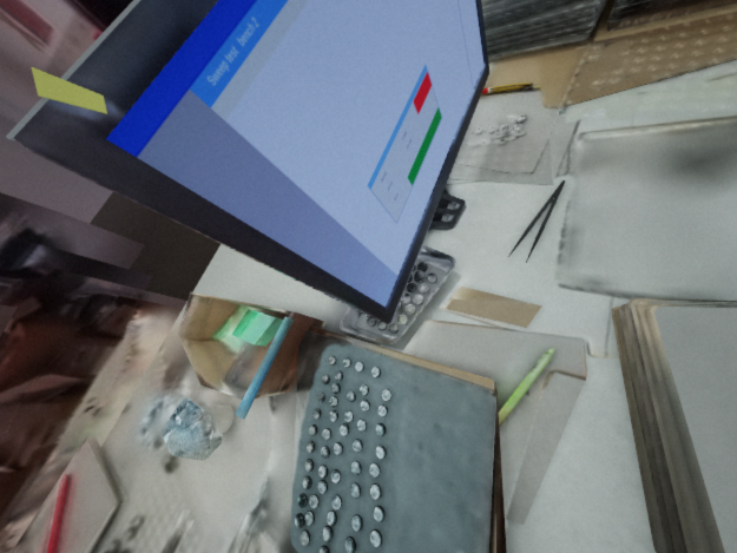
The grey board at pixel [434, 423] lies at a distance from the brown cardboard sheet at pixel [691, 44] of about 64.8 cm.
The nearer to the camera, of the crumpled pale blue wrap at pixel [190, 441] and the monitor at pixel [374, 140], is the monitor.
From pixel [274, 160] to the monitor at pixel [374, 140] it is 10.2 cm.
